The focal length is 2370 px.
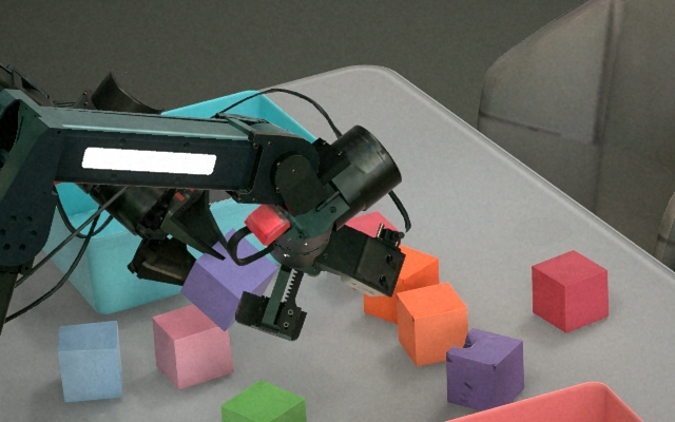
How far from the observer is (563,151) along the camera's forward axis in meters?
3.099

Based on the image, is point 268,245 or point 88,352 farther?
point 88,352

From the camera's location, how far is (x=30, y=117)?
1859mm

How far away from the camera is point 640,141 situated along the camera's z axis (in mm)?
3066

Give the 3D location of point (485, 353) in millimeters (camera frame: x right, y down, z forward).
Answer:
(150, 144, 2396)

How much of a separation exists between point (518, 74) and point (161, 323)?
766mm

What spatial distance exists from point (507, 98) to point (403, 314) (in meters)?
0.638

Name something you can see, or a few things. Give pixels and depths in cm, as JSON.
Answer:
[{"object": "pink block", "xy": [197, 358], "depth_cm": 247.3}, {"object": "blue block", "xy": [84, 380], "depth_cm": 246.0}, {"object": "red block", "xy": [572, 275], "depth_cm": 252.8}, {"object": "orange block", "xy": [418, 314], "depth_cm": 247.1}, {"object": "purple block", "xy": [479, 383], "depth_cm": 239.5}]

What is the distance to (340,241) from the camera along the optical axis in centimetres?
210.9

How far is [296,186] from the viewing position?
198.0cm

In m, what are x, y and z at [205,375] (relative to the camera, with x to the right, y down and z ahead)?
(-0.139, 0.172, 2.487)

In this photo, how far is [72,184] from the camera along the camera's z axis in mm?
2818

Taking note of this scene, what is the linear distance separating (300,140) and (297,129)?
823 mm

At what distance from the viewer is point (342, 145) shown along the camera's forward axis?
2.036 metres

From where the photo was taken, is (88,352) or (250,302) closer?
(250,302)

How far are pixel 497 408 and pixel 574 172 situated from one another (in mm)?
932

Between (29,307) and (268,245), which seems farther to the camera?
(29,307)

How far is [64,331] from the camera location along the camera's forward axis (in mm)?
2482
